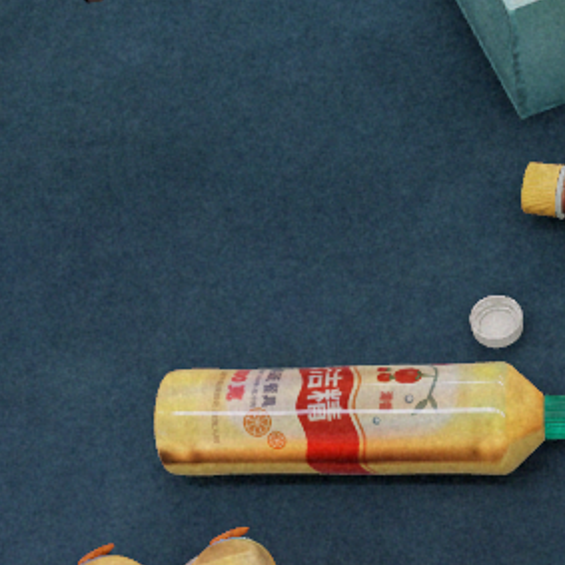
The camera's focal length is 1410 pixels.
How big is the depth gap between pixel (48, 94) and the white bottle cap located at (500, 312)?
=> 19.1cm
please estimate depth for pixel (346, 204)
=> 88.1cm
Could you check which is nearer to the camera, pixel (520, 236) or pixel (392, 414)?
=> pixel (392, 414)
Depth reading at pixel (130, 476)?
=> 80.4cm
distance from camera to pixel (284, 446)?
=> 74.0cm
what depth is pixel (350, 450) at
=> 73.1cm
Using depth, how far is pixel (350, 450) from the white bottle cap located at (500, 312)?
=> 13.7cm
